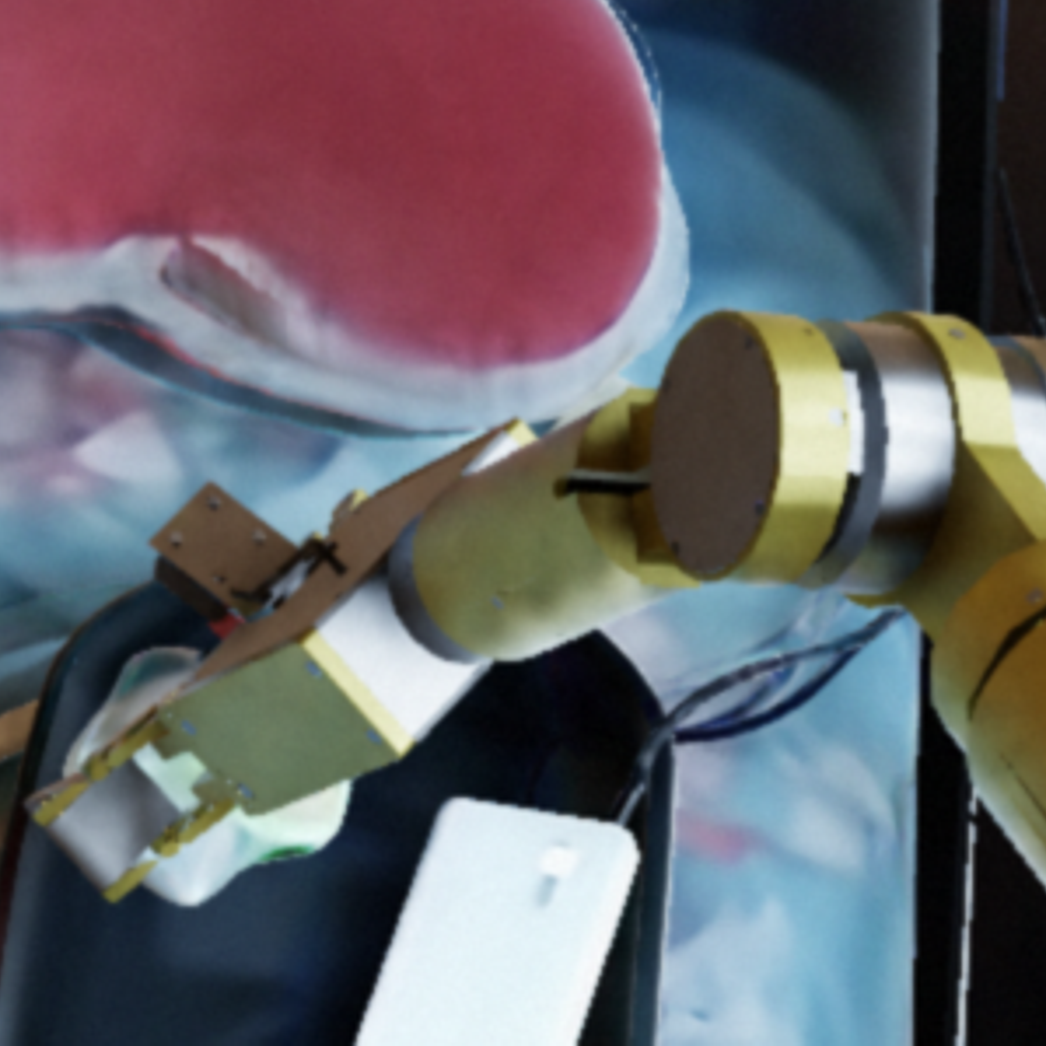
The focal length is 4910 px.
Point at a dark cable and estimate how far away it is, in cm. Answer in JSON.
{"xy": [659, 736], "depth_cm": 146.8}
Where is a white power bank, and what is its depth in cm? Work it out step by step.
Pixel: (533, 907)
Endpoints: (406, 907), (597, 972)
Size in the image = √((597 − 406)² + (972 − 907)²) = 202 px
Physical size ≈ 6.2 cm
Distance from the camera = focal length × physical size ÷ size in the image = 4910 × 6.2 ÷ 202 = 150.7 cm
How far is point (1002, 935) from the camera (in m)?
1.95
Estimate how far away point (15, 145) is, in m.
1.65
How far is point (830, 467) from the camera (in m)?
1.10
